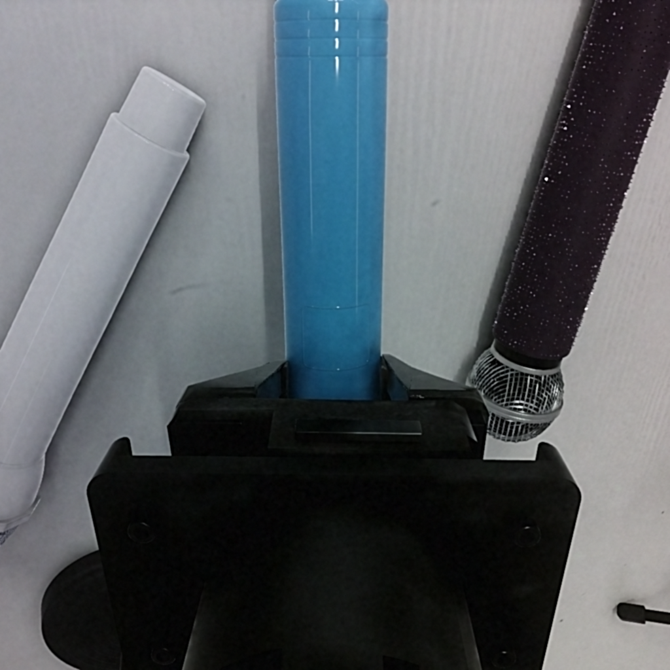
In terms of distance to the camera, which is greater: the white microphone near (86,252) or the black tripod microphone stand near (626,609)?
the black tripod microphone stand
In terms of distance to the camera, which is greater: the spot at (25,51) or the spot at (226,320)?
the spot at (226,320)
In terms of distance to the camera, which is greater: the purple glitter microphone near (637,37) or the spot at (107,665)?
the spot at (107,665)
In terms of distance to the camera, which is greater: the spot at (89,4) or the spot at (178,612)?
the spot at (89,4)
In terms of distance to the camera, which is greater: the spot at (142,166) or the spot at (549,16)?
the spot at (549,16)
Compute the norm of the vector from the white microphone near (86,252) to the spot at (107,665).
approximately 11.2 in
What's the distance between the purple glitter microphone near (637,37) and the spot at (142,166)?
approximately 7.7 in
